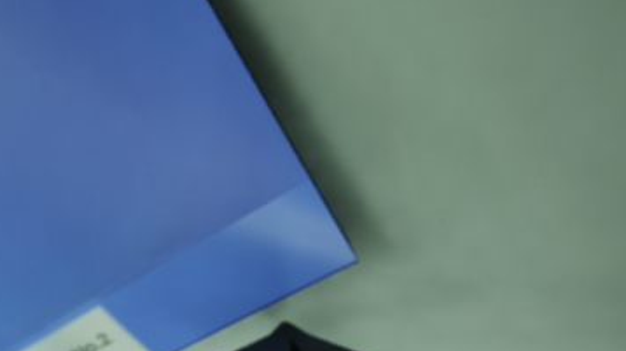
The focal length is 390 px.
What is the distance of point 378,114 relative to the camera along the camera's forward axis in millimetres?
142

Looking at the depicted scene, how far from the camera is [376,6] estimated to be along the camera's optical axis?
5.06 inches

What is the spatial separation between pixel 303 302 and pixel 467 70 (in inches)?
4.41

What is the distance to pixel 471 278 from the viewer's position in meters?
0.18

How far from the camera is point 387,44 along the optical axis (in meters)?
0.13

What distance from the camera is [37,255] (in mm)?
124

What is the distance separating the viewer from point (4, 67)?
0.11 metres

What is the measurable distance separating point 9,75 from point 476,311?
205 millimetres

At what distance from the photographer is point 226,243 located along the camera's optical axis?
13.3 centimetres

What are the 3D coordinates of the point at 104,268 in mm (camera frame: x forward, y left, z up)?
(129, 77, -34)

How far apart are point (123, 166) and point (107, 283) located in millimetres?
47

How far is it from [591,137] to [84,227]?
0.599 feet

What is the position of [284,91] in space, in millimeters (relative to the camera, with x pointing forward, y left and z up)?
(135, 11, 27)

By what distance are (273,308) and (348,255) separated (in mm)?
54

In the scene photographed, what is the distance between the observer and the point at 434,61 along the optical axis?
0.451 ft

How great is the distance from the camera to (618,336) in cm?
20.1

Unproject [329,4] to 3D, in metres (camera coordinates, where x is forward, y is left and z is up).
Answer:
(0.127, -0.003, 0.050)
